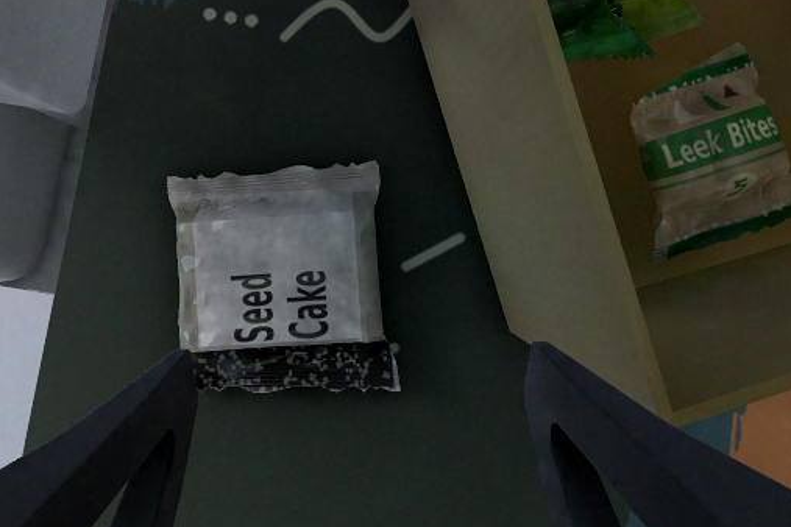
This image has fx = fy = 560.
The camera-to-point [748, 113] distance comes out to 0.187 m.
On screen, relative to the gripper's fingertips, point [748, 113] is higher.
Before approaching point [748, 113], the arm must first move 0.130 m right and 0.023 m up.
